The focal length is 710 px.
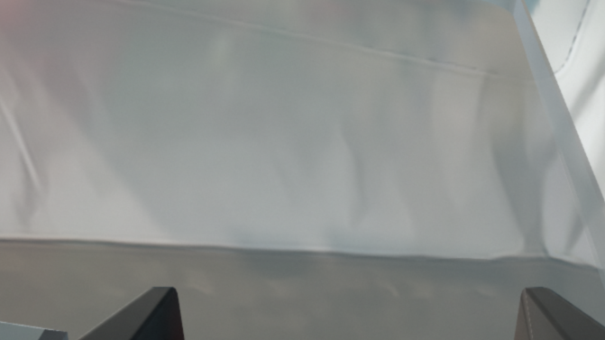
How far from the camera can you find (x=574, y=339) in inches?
2.46

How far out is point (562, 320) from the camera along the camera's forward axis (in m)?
0.067

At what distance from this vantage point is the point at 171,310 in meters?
0.079

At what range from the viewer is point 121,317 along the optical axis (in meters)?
0.071

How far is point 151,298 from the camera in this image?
2.99 inches
